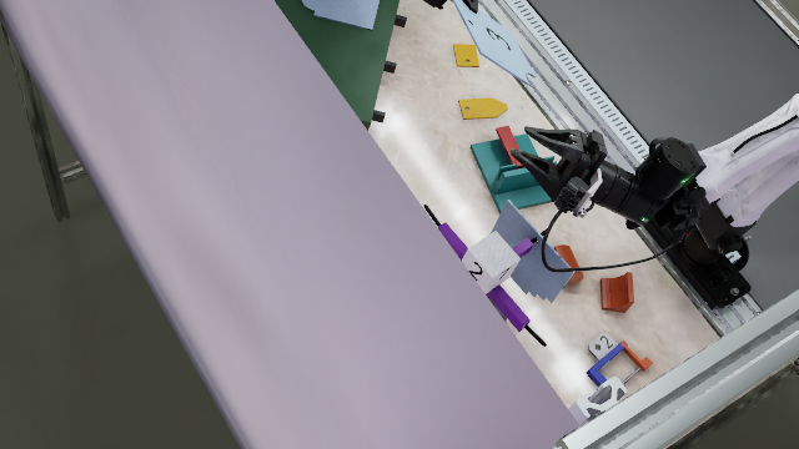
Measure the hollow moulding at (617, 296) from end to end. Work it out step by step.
Physical span: about 5.8 cm
Edge pixels: (616, 277), (618, 311)
Span in the image = sqrt((618 - 616)^2 + (311 - 277)^2) = 34 px
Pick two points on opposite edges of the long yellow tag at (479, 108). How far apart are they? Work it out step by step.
Physical span: about 8.6 cm
Edge pixels: (460, 109), (506, 107)
Span in the image = sqrt((506 - 460)^2 + (109 - 107)^2) = 46 px
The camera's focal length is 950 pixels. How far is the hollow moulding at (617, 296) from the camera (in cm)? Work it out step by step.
Distance from the camera = focal length * physical span / span in the image = 950 * 5.8 / 34 = 162.1 cm
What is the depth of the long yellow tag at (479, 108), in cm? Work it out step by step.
Distance from the camera = focal length * physical span / span in the image = 950 * 8.6 / 46 = 177.6 cm
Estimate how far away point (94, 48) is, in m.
1.123
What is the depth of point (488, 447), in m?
0.615
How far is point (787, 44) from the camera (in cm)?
190.6
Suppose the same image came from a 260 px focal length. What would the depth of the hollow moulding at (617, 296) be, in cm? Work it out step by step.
Distance from the camera = focal length * physical span / span in the image = 260 * 5.8 / 34 = 44.4 cm
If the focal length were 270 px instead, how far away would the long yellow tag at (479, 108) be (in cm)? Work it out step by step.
Distance from the camera = focal length * physical span / span in the image = 270 * 8.6 / 46 = 50.5 cm
